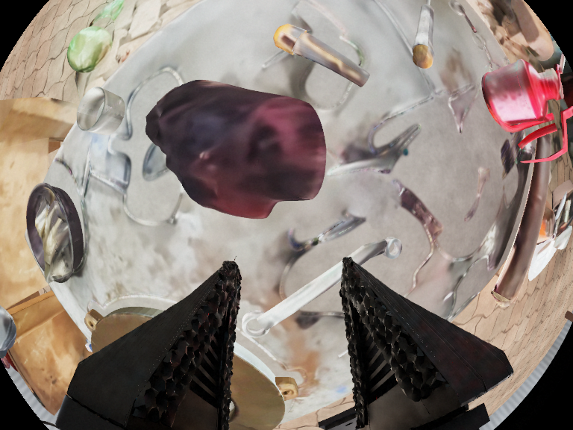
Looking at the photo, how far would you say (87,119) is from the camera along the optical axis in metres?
0.16

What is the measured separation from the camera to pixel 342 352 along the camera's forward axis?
23.3cm

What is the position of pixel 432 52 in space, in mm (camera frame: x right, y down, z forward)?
(162, -180, 160)

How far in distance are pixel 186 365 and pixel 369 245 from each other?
19.5 centimetres

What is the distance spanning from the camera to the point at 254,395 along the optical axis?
0.724ft

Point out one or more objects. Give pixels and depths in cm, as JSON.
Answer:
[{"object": "small metal cup", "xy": [99, 119], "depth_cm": 15.0}, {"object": "orange tipped screwdriver", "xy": [284, 39], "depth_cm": 15.8}, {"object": "dark brown handle", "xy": [512, 266], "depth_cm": 20.8}, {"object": "silver wrench", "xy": [290, 303], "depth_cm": 20.2}, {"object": "red oil can", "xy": [499, 93], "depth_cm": 16.2}]

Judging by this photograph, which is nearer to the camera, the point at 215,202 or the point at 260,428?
the point at 215,202

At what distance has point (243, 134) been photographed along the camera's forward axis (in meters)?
0.17

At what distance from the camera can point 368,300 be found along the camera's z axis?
0.213 ft

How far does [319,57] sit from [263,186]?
13.2 cm

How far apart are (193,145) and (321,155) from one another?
0.367 feet

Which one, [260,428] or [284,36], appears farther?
[260,428]

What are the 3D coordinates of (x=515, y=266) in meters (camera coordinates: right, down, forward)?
(0.353, 0.080, 0.202)

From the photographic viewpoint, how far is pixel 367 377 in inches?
2.53

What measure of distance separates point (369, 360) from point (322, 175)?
15.7cm

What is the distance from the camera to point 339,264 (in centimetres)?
20.3

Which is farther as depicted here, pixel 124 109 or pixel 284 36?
pixel 124 109

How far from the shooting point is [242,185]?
17.8 cm
